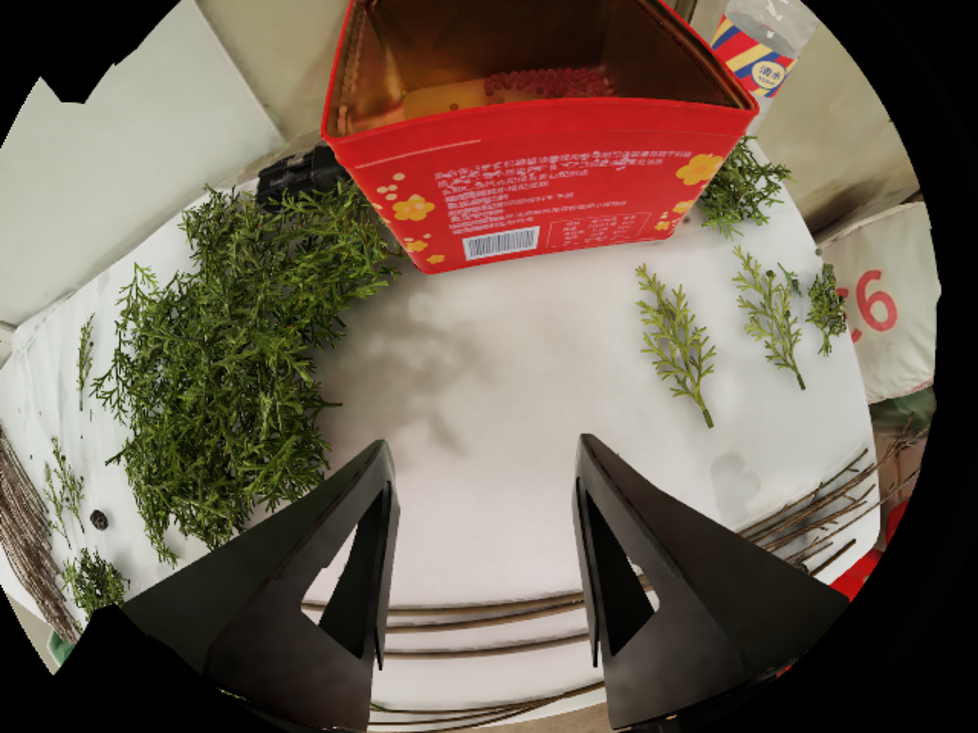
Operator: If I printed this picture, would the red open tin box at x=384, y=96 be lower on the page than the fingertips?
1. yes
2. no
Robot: 2
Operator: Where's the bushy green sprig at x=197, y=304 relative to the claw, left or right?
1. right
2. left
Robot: 2
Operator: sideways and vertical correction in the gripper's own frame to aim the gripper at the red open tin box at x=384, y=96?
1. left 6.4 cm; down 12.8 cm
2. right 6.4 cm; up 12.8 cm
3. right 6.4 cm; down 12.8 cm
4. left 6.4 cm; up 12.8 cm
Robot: 4
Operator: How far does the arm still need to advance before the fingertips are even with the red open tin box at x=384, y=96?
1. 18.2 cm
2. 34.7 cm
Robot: 1
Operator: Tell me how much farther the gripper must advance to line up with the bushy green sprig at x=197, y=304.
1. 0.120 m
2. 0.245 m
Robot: 1
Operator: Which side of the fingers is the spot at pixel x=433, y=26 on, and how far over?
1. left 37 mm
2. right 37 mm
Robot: 1
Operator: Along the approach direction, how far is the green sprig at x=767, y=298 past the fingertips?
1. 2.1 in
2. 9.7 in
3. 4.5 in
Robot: 3
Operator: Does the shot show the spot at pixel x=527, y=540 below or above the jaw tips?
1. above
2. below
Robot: 2
